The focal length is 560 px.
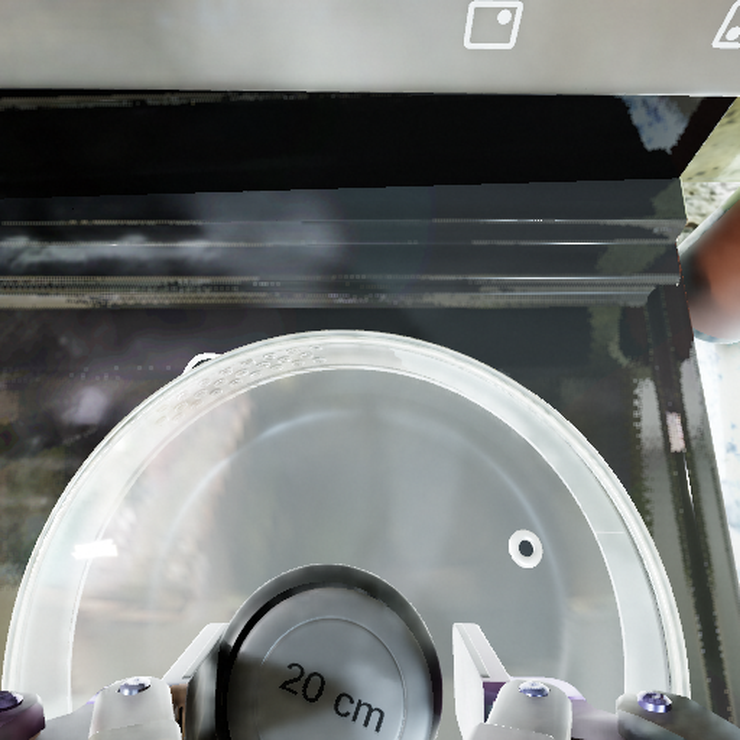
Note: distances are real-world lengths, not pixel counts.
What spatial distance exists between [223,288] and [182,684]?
24.7cm

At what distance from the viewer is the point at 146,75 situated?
177 millimetres

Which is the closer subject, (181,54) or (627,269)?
(181,54)

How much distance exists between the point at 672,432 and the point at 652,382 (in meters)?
0.029

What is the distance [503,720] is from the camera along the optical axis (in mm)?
85

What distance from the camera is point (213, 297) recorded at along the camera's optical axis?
1.061 feet

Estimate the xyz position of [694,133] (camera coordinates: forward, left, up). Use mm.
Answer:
(285, -166, 121)

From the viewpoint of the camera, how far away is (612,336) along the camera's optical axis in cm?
31.6

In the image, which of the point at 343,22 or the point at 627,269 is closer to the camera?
the point at 343,22

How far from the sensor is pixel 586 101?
26.5cm

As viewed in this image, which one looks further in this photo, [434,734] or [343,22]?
[343,22]

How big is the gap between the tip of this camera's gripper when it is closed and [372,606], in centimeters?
2.9

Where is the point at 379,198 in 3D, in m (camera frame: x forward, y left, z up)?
(0.313, -0.005, 0.096)

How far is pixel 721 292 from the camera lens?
0.323 m

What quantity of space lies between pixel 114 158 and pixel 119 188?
0.024 metres

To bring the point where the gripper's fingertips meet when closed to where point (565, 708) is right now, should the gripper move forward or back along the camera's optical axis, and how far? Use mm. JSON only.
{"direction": "back", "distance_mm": 52}

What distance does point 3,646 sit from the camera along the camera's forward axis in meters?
0.271

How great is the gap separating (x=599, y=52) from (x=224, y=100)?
6.55 inches

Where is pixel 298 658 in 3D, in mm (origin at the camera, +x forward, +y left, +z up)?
(120, 15, -62)

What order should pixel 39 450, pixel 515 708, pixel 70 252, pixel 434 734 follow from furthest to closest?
pixel 70 252 > pixel 39 450 > pixel 434 734 > pixel 515 708

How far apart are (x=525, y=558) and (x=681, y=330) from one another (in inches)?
8.34

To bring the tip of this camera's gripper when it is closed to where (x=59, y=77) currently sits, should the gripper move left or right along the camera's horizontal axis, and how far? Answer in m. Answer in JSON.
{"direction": "left", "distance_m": 0.093}

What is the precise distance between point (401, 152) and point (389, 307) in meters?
0.084

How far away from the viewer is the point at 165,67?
175 mm

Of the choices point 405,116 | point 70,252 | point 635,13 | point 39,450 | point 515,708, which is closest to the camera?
point 515,708

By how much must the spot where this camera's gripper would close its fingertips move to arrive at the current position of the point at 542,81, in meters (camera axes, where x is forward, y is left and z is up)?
(0.036, -0.061, 0.166)

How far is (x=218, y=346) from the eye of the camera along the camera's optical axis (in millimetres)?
316
